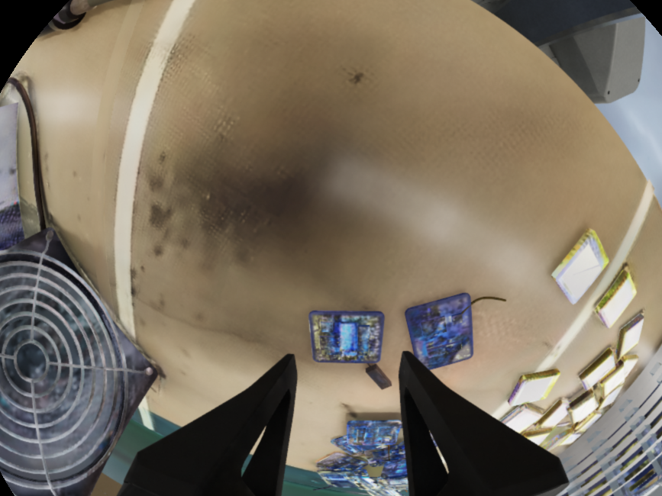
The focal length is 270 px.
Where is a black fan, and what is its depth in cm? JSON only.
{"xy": [69, 410], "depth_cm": 7.1}
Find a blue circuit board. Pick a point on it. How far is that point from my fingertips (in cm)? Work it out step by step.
Where the fingertips would meet: at (347, 364), depth: about 11.1 cm
Blue circuit board: at (357, 345), depth: about 12.1 cm
Ahead = object depth - fingertip depth = 12.1 - 11.1 = 1.0 cm
Right of the fingertips: about 0.4 cm
Down from the fingertips: about -0.6 cm
Total distance = sqrt(ahead^2 + right^2 + down^2) = sqrt(1.0^2 + 0.4^2 + (-0.6)^2) = 1.2 cm
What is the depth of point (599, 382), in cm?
14.0
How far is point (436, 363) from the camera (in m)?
0.13
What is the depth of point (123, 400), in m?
0.11
